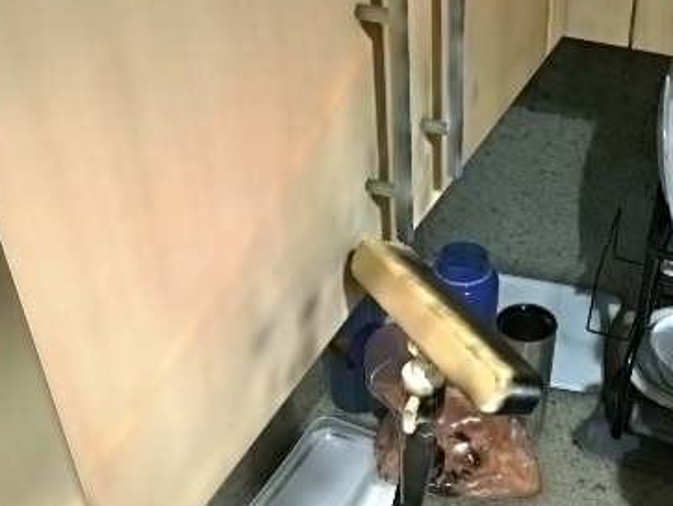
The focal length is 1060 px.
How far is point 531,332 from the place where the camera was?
4.631 ft

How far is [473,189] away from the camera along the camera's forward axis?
65.73 inches

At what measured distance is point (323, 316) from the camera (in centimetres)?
73.3

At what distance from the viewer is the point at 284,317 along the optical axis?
2.228ft

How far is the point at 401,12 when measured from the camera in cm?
65.8

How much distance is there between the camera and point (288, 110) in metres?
0.624

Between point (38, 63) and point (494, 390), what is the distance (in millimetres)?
304

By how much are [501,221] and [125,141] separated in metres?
1.238

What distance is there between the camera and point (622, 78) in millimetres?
1447

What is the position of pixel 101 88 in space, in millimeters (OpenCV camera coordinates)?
(-98, -69, 470)

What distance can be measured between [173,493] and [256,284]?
0.425ft

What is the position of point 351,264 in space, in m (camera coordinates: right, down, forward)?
(0.011, 0.008, 0.724)

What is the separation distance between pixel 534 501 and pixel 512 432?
9.5cm

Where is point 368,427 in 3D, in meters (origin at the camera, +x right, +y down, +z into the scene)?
(0.045, 0.245, 1.483)

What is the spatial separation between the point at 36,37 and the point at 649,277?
105.4cm

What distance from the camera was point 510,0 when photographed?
0.944 metres

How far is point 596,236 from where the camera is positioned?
1.609 metres
